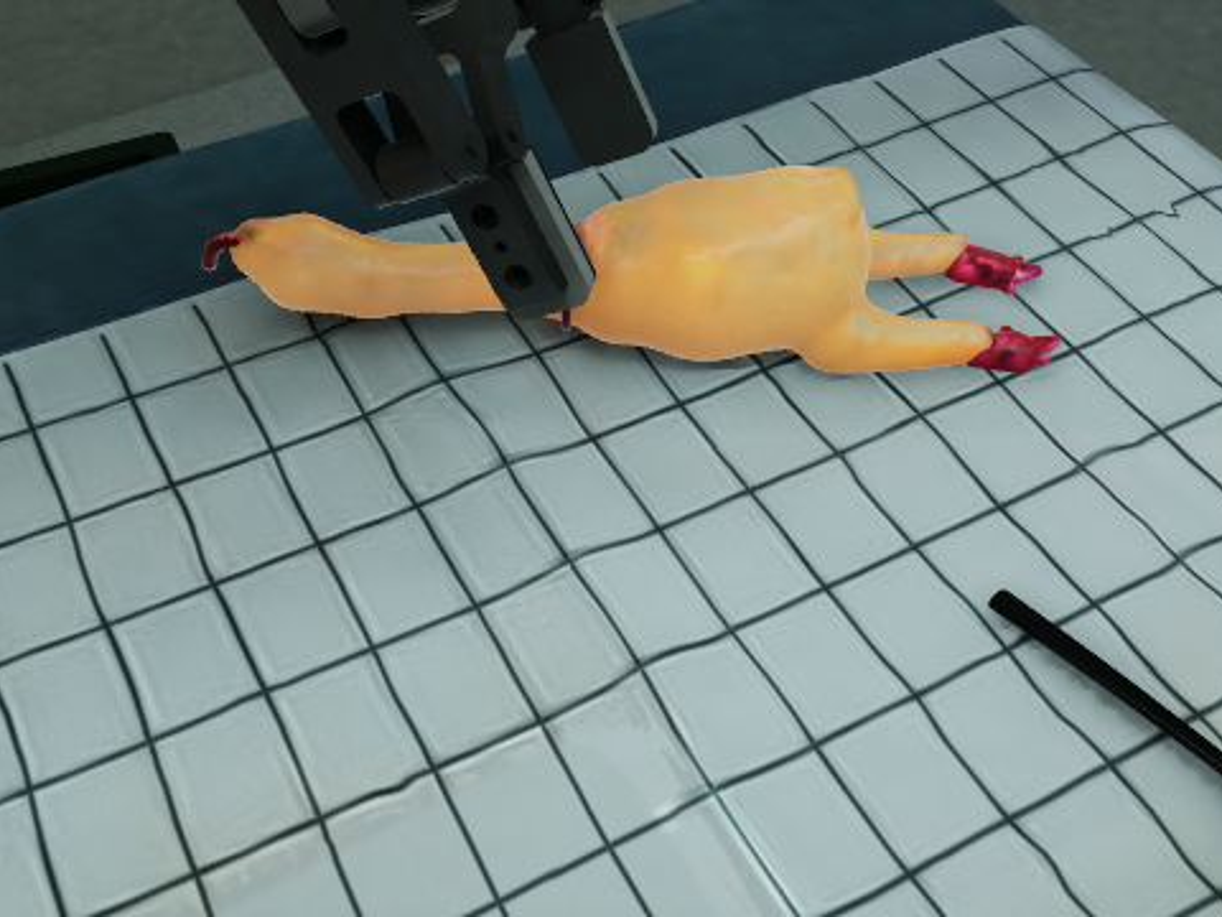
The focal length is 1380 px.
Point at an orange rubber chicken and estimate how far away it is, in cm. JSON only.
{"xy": [731, 261], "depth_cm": 49.5}
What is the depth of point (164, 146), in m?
1.503
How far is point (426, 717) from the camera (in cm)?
43.2
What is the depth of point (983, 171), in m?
0.608
